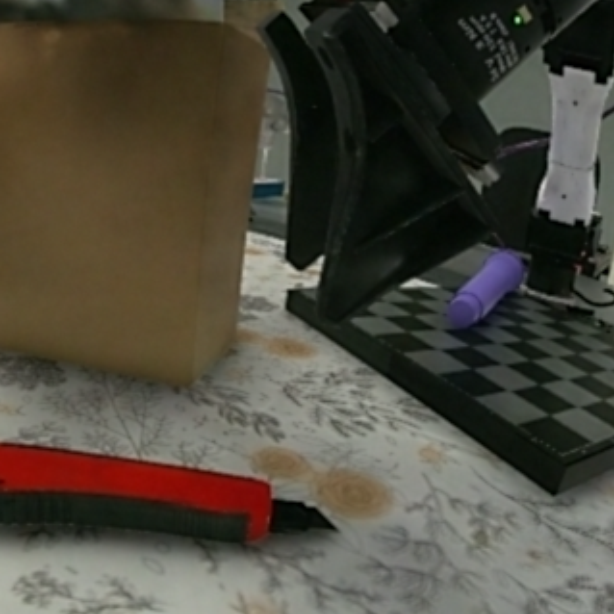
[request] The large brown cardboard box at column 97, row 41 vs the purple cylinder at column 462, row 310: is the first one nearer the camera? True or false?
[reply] true
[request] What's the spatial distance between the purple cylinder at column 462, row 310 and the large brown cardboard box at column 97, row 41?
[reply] around 34.2cm
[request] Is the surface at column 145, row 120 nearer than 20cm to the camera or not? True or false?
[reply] false
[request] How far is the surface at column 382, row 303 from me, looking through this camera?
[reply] around 52.0cm
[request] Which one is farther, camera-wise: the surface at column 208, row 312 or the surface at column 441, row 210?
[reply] the surface at column 208, row 312
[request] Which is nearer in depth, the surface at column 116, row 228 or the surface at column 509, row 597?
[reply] the surface at column 509, row 597
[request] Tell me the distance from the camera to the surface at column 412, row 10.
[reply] around 17.1cm
